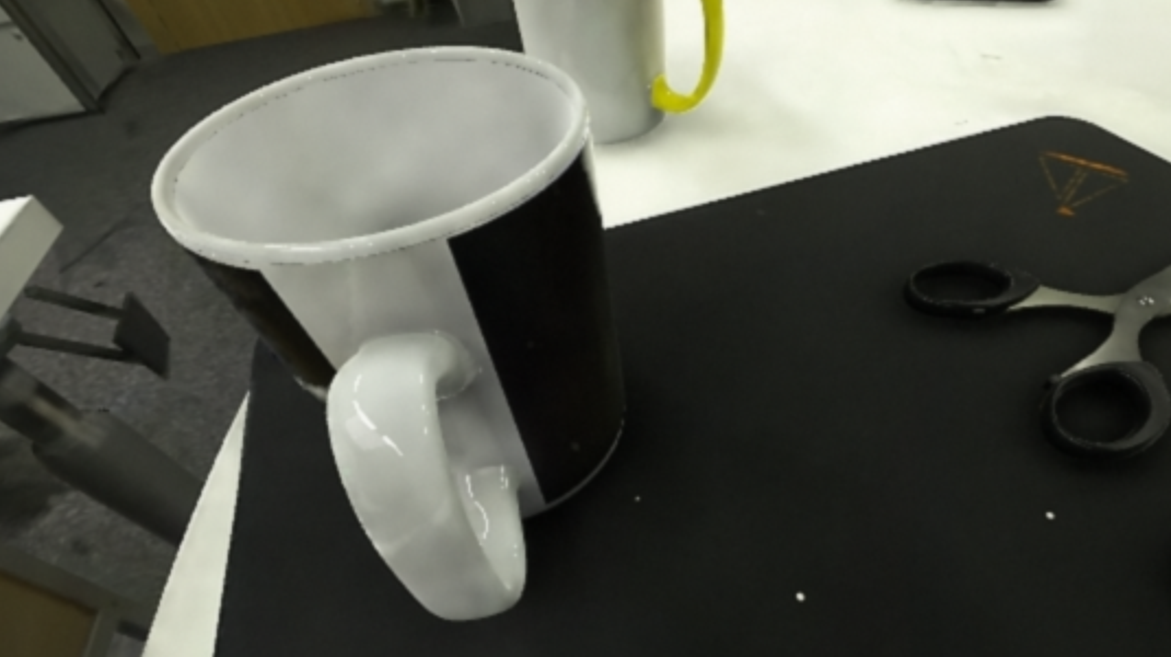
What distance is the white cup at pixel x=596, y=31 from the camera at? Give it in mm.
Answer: 273 mm.
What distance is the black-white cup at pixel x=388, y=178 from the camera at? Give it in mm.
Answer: 160 mm.
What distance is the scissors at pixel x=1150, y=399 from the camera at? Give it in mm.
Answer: 172 mm.
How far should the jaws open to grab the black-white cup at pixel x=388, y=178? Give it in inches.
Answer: 3.0 in.
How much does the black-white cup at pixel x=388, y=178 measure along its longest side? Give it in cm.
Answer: 12.9 cm.
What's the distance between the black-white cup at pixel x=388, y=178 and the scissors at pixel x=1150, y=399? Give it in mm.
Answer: 244 mm.
